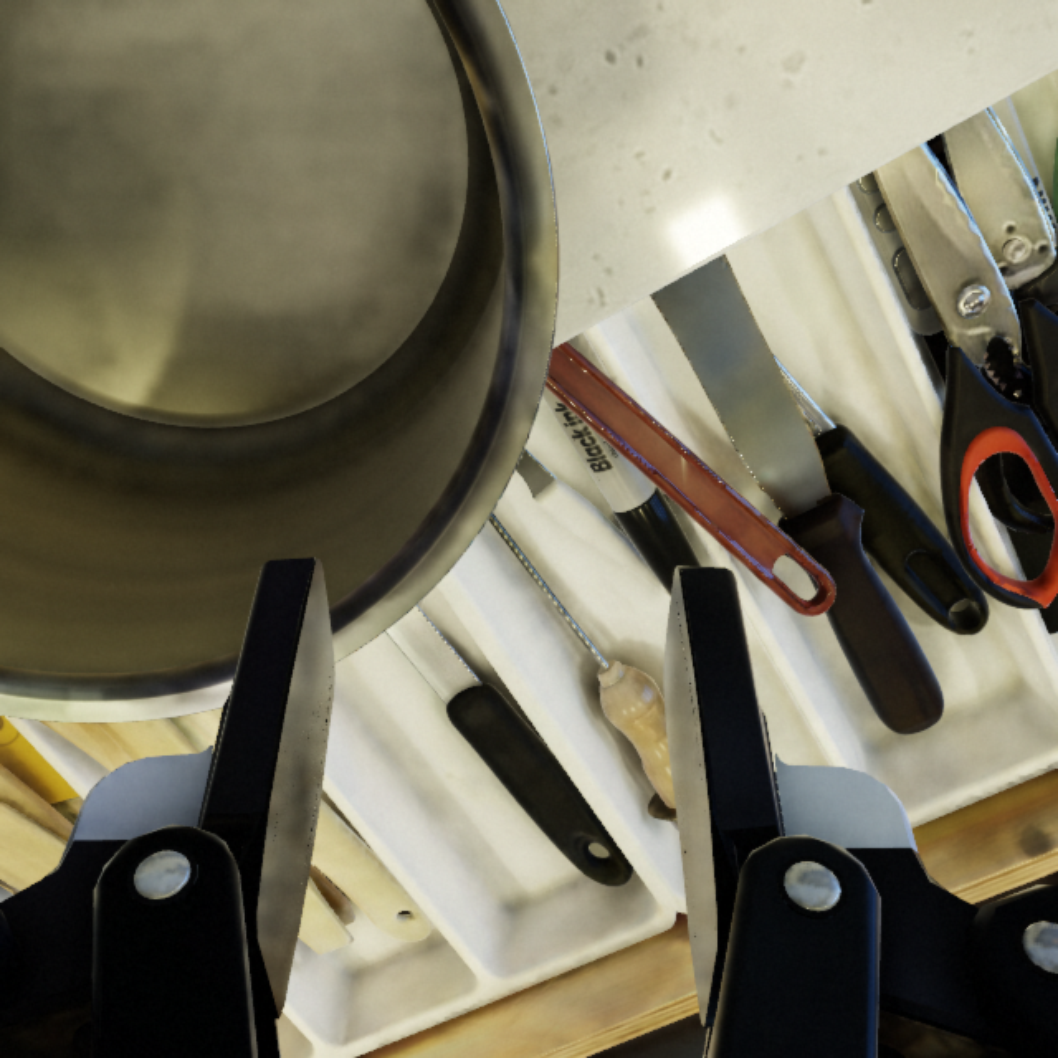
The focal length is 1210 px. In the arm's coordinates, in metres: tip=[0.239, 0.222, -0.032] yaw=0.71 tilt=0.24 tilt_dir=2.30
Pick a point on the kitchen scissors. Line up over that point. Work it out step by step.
Kitchen scissors: at (949, 227)
Where the gripper would land: (509, 420)
Gap right in the picture ≈ 0.139 m
Gap up in the picture ≈ -0.018 m (measured in the arm's xy plane; from this camera angle, the point appears above the landing spot)
Picture right, in the arm's axes = (cos(yaw), sin(yaw)) = (cos(0.71), sin(0.71)) = (0.758, 0.652)
Picture up, in the arm's axes = (-sin(yaw), cos(yaw)) = (-0.652, 0.758)
Move = gap right × picture right + gap up × picture up = 0.139 × (0.758, 0.652) + (-0.018) × (-0.652, 0.758) = (0.117, 0.077) m
Target = tip + move = (0.239, 0.222) + (0.117, 0.077) = (0.356, 0.299) m
Length of the move = √(0.117² + 0.077²) = 0.140 m
Already lined up (within 0.02 m)? 0.140 ≥ 0.02, so no
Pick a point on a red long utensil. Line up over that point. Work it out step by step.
Red long utensil: at (688, 485)
Where the gripper would land: (509, 420)
Gap right in the picture ≈ 0.059 m
Gap up in the picture ≈ -0.110 m
Picture right, in the arm's axes = (cos(yaw), sin(yaw)) = (cos(0.71), sin(0.71)) = (0.758, 0.652)
Picture up, in the arm's axes = (-sin(yaw), cos(yaw)) = (-0.652, 0.758)
Move = gap right × picture right + gap up × picture up = 0.059 × (0.758, 0.652) + (-0.110) × (-0.652, 0.758) = (0.116, -0.045) m
Target = tip + move = (0.239, 0.222) + (0.116, -0.045) = (0.355, 0.177) m
Length of the move = √(0.116² + (-0.045)²) = 0.124 m
Already lined up (within 0.02 m)? 0.124 ≥ 0.02, so no
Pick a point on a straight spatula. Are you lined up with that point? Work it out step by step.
Straight spatula: at (772, 422)
Where the gripper would land: (509, 420)
Gap right in the picture ≈ 0.091 m
Gap up in the picture ≈ -0.092 m
Picture right, in the arm's axes = (cos(yaw), sin(yaw)) = (cos(0.71), sin(0.71)) = (0.758, 0.652)
Picture up, in the arm's axes = (-sin(yaw), cos(yaw)) = (-0.652, 0.758)
Move = gap right × picture right + gap up × picture up = 0.091 × (0.758, 0.652) + (-0.092) × (-0.652, 0.758) = (0.129, -0.010) m
Target = tip + move = (0.239, 0.222) + (0.129, -0.010) = (0.368, 0.212) m
Length of the move = √(0.129² + (-0.010)²) = 0.129 m
Lined up (within 0.02 m)? 0.129 ≥ 0.02, so no
